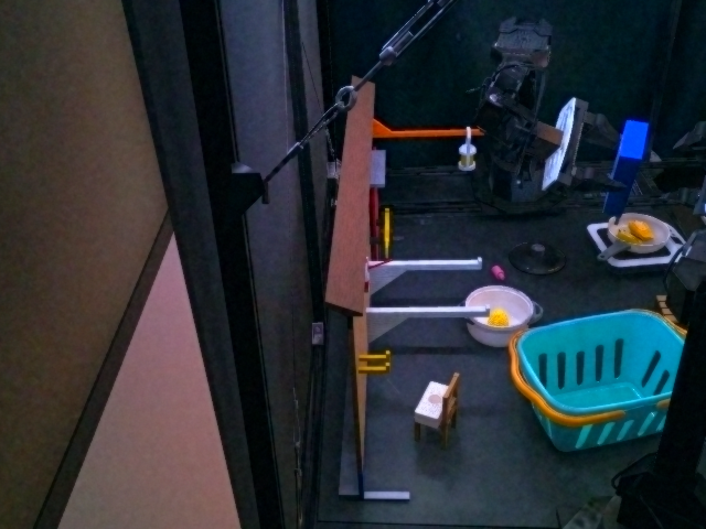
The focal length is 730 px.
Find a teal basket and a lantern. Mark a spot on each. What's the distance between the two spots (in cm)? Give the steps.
Teal basket: pixel (637, 410), depth ≈ 102.1 cm
Lantern: pixel (467, 149), depth ≈ 131.4 cm
Gap across the image ≈ 45.3 cm
Depth gap = 131.4 - 102.1 = 29.3 cm
Distance = sqrt(gap across the image^2 + depth gap^2) = sqrt(45.3^2 + 29.3^2) = 53.9 cm
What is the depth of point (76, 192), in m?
2.123
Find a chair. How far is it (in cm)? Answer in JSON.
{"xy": [448, 413], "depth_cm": 107.1}
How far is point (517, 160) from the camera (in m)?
1.116
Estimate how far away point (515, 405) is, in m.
1.171
